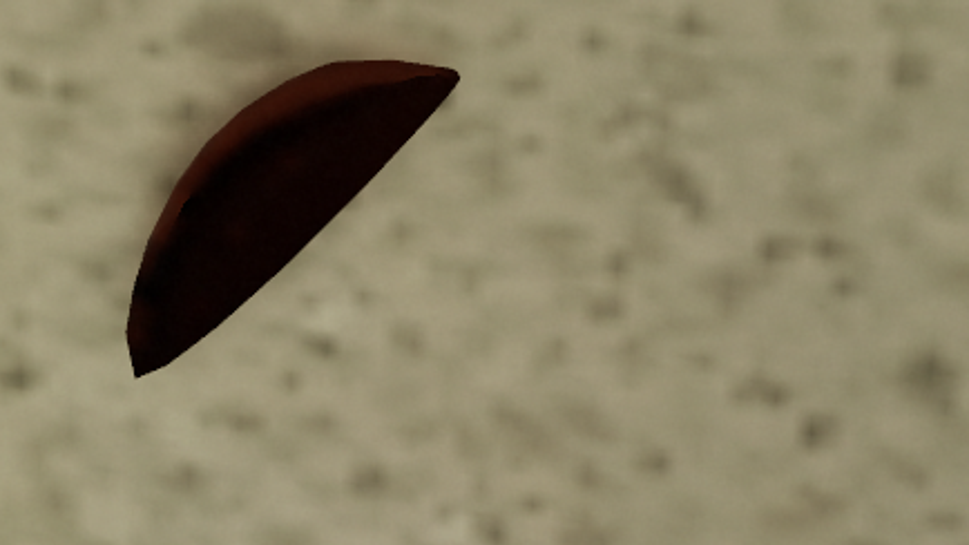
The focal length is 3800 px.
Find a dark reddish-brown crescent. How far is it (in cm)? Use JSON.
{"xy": [266, 190], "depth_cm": 39.4}
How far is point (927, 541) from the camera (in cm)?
39.5
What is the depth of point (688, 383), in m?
0.39
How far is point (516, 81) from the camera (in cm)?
38.5
